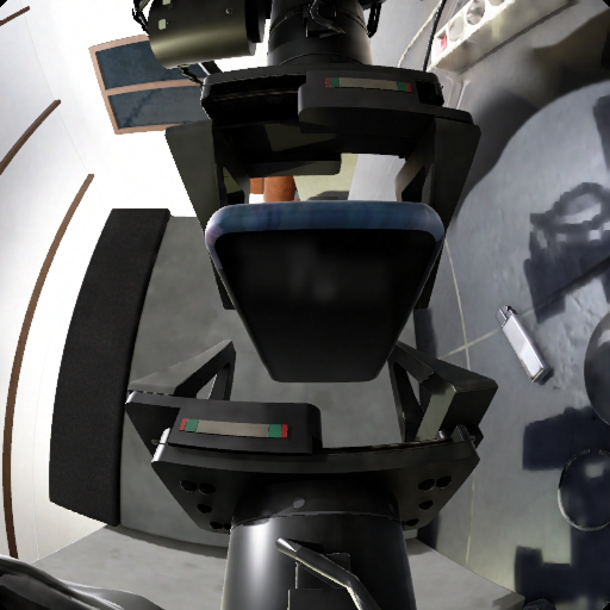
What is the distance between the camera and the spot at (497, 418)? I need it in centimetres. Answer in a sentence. The z-distance from the camera to the spot at (497, 418) is 22.0 centimeters.
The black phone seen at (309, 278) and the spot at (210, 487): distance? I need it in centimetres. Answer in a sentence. In the real scene, the black phone seen at (309, 278) and the spot at (210, 487) are separated by 7.6 centimeters, point to point.
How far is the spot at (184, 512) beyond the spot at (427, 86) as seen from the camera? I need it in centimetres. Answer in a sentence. Behind the spot at (427, 86), at a greater camera distance, sits the spot at (184, 512), by 18.5 centimeters.
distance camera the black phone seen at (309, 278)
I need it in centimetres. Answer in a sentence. The distance from the camera to the black phone seen at (309, 278) is 10.0 centimeters.
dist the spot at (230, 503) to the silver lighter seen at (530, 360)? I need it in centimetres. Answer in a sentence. Measured in 3D, the distance from the spot at (230, 503) to the silver lighter seen at (530, 360) is 22.8 centimeters.
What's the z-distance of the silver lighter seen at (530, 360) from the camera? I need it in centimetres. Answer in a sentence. The image puts the silver lighter seen at (530, 360) at a depth of 18.1 centimeters.
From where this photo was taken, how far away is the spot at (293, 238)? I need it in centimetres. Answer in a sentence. The camera is separated from the spot at (293, 238) by 8.4 centimeters.
